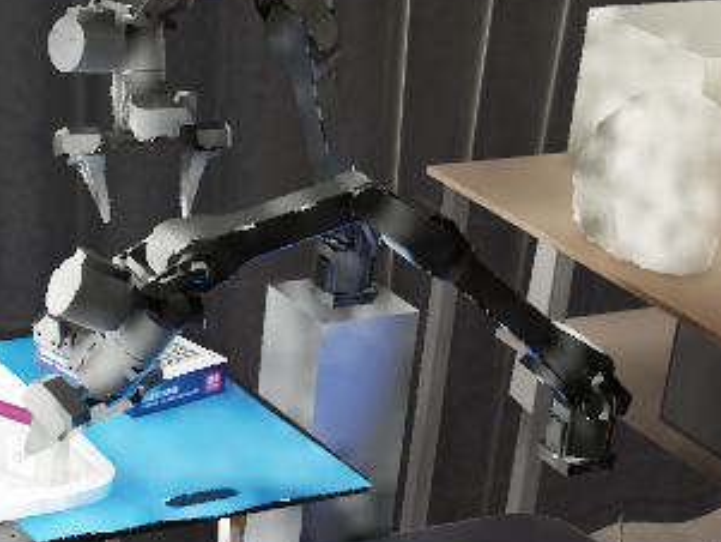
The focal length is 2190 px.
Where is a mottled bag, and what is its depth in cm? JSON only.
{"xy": [657, 217], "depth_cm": 283.1}
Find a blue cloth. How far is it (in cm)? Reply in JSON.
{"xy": [200, 447], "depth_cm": 233.6}
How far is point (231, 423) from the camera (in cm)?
239.5
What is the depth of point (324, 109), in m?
2.574
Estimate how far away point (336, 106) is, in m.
2.585
